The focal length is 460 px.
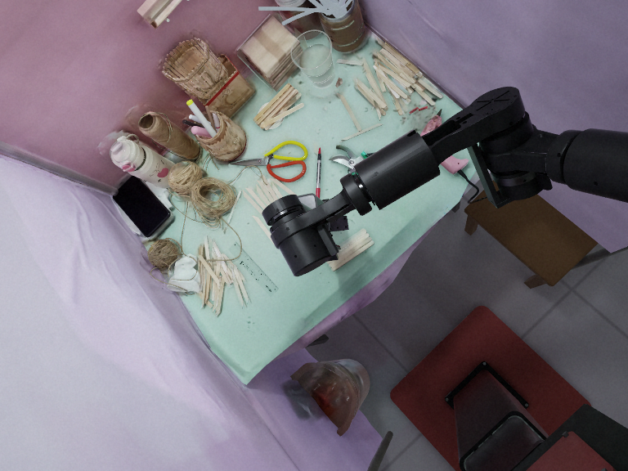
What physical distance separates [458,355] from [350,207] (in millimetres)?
1166

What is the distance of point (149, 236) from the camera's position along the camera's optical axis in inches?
45.49

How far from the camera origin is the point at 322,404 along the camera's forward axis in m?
1.343

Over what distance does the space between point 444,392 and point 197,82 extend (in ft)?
4.159

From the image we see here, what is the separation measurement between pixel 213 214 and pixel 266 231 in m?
0.145

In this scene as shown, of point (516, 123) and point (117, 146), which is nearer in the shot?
point (516, 123)

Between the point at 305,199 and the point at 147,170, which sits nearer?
the point at 305,199

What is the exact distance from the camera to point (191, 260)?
43.53 inches

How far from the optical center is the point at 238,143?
112.0 cm

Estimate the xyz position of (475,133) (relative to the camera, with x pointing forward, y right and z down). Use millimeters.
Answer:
(596, 208, -131)

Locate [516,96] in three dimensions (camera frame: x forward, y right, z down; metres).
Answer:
(0.582, 0.255, -0.174)

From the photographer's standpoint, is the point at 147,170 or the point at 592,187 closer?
the point at 592,187

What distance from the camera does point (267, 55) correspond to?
1.105m

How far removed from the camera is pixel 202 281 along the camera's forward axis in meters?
1.115

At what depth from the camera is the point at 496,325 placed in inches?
62.53

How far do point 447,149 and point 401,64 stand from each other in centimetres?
54.0

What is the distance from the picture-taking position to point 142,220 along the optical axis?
1164 mm

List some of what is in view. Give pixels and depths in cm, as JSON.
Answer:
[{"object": "black phone", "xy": [141, 195], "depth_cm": 117.8}, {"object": "white glue sticks", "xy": [339, 6], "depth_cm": 100.7}, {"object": "tall craft stick holder", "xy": [216, 75], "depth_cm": 103.2}]
